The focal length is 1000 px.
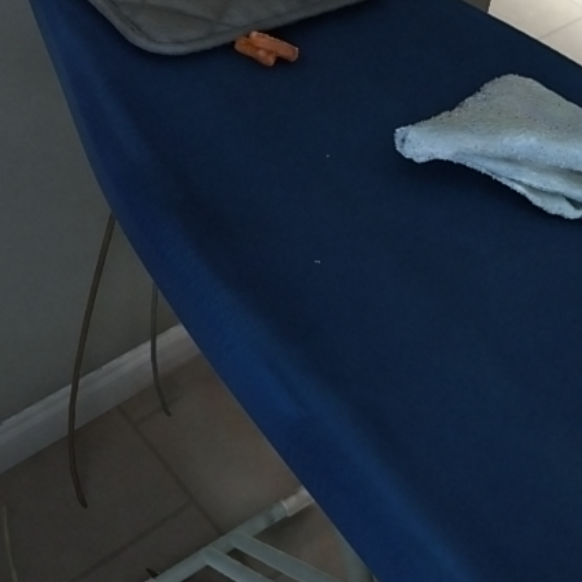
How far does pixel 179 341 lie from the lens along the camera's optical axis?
1.550 meters

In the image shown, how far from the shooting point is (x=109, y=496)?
1450 millimetres

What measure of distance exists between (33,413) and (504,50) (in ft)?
3.167

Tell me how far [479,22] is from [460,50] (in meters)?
0.043

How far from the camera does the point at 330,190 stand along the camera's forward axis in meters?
0.575

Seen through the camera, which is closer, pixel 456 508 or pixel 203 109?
pixel 456 508

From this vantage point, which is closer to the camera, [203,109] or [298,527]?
[203,109]

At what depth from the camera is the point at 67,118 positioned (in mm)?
1123

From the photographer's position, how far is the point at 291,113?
0.618 m

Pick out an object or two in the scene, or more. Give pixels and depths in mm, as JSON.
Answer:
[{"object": "small towel", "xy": [511, 144], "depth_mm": 563}, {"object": "small orange chunks", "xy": [255, 40], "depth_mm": 645}]

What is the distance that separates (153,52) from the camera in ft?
2.120

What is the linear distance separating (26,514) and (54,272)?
374 millimetres

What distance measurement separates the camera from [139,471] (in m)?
1.478

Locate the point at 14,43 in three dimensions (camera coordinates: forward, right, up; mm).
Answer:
(1010, -281, 252)

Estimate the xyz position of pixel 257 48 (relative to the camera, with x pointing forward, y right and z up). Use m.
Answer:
(0.644, -0.022, 0.158)

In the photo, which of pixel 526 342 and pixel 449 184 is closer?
pixel 526 342

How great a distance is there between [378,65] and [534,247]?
0.181 meters

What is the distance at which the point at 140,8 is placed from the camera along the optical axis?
25.97 inches
